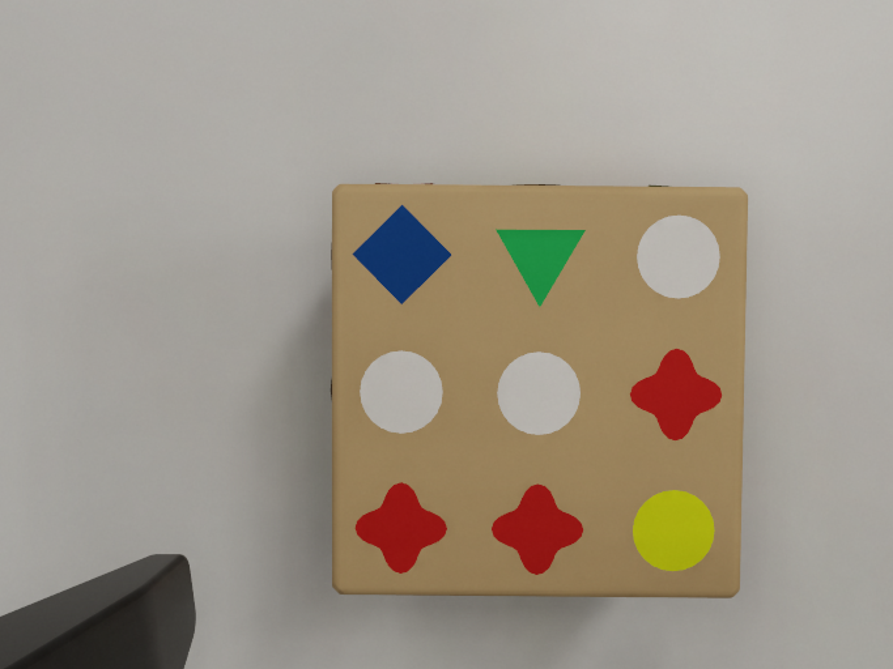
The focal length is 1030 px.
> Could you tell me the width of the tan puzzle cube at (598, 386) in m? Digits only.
0.055
